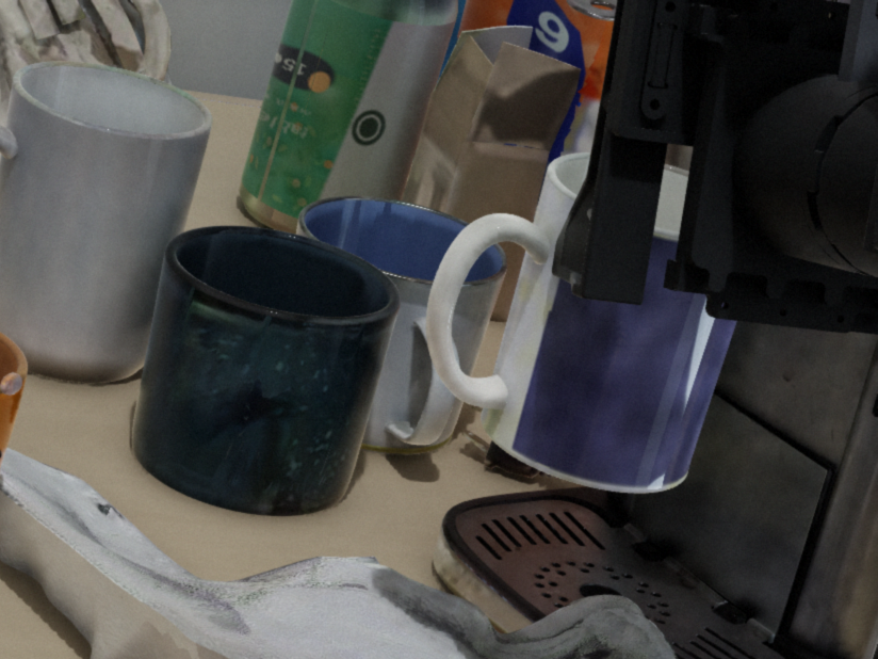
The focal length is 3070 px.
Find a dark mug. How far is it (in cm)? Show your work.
Location: (212, 384)
Opposite edges: (148, 343), (373, 400)
Apparent size = √((373 - 148)² + (400 - 343)²) = 232 px
True size ≈ 9.9 cm
Depth = focal length × true size / apparent size = 3070 × 9.9 / 232 = 131.0 cm
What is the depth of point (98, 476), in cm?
130.9
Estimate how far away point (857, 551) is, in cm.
122.0
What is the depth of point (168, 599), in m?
1.111
